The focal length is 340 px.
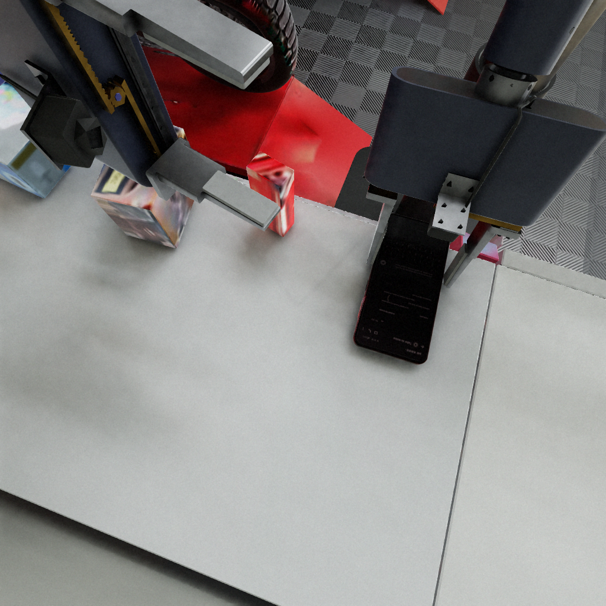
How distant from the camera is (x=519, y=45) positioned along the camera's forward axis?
0.700 feet

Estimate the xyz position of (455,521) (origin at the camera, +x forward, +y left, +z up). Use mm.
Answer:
(320, -143, -206)

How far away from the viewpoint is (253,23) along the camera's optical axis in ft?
3.952

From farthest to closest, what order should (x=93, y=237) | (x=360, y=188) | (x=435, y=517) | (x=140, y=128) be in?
(x=360, y=188) > (x=93, y=237) > (x=435, y=517) > (x=140, y=128)

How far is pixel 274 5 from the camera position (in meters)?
1.116

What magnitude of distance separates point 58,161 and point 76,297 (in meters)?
0.244

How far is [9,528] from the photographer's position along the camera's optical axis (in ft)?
0.977

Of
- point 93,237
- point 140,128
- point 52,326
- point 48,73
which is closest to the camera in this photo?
point 48,73

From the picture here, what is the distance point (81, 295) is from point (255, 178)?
23.3 cm

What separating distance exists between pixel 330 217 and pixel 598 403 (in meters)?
0.354

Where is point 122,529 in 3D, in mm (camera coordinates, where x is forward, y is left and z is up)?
(310, 164, -206)

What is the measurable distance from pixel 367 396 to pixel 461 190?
21.3cm

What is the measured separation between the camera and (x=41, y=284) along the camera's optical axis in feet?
1.249

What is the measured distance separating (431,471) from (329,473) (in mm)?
100

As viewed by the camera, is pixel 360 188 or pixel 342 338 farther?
pixel 360 188

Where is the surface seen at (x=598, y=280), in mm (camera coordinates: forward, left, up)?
(404, -350, 27)

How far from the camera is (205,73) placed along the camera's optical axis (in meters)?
1.547

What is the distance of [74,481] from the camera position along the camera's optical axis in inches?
12.62

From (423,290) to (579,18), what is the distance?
234mm

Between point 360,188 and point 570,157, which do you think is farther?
point 360,188

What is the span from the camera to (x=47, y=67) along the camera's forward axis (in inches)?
6.66

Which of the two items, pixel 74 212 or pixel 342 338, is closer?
pixel 342 338

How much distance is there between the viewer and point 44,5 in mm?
137
